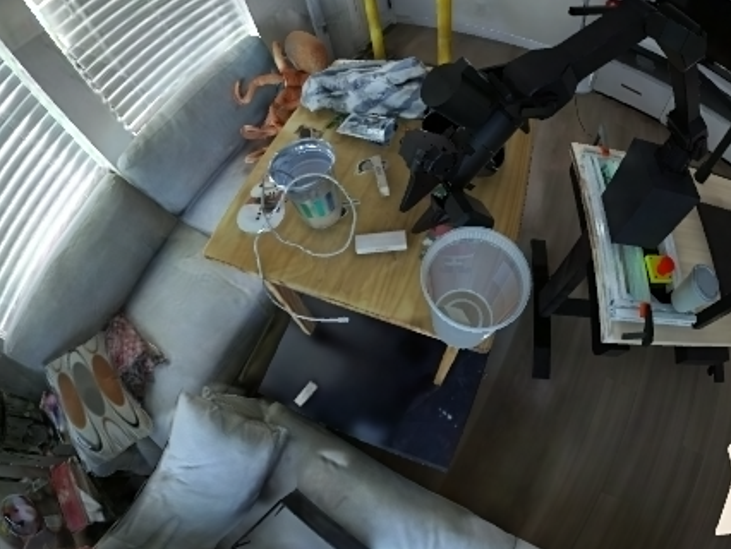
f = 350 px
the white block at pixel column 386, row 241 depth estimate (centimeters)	52
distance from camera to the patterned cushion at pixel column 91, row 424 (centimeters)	82
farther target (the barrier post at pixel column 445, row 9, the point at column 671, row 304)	barrier post at pixel column 445, row 9
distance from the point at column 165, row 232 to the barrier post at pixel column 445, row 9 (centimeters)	147
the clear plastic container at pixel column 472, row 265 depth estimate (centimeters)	42
